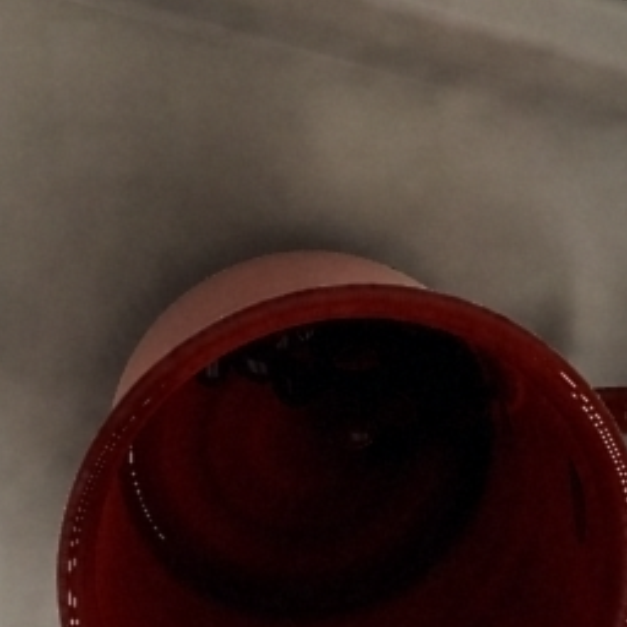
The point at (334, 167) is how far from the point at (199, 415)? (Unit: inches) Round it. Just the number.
2
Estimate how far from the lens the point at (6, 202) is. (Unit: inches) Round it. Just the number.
11
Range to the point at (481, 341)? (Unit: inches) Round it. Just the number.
8
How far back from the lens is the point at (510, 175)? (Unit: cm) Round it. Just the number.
29
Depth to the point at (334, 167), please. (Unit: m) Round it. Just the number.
0.28
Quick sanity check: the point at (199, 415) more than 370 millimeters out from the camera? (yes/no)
No
